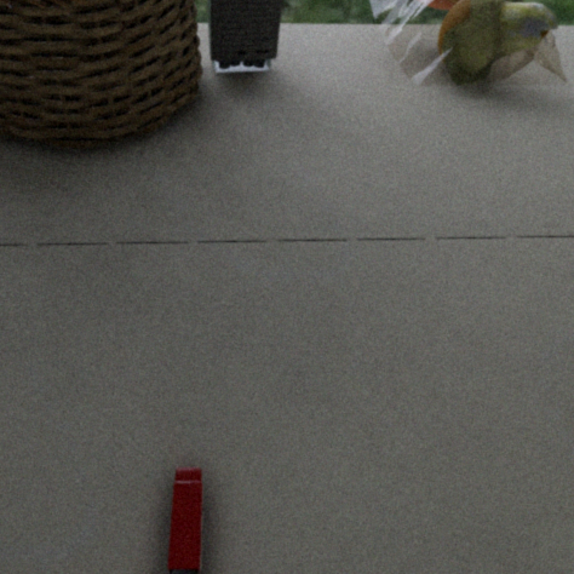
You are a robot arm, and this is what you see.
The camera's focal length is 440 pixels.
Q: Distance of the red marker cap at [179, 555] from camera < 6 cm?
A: No
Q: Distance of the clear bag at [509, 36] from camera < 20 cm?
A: No
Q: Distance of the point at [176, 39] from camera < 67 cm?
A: Yes
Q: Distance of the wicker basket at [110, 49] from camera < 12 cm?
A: No
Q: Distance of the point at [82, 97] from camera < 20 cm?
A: No
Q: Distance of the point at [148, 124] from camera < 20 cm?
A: No
